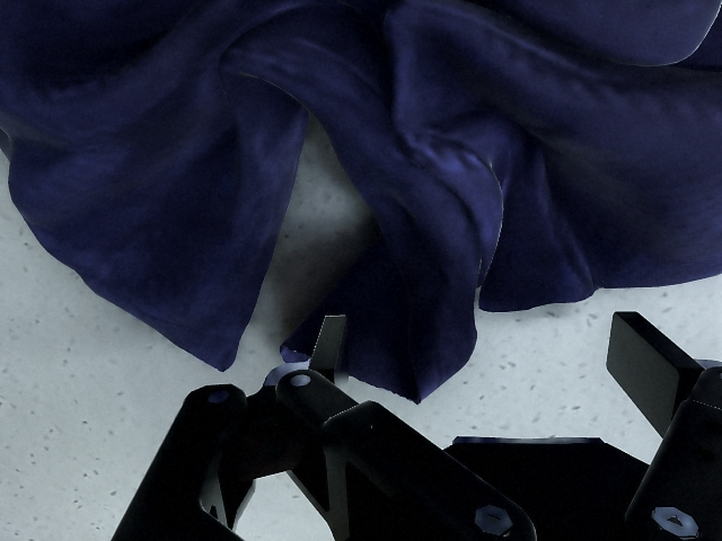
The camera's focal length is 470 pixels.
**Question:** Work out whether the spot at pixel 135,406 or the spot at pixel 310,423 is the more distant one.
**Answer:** My answer is the spot at pixel 135,406.

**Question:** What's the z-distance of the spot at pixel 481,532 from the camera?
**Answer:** Approximately 6.6 centimetres.

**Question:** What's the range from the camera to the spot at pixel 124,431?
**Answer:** I'd say 20.7 centimetres.

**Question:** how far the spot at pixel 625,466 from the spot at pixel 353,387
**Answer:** Roughly 11.9 centimetres in a straight line.

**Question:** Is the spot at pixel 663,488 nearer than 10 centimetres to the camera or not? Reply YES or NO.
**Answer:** YES

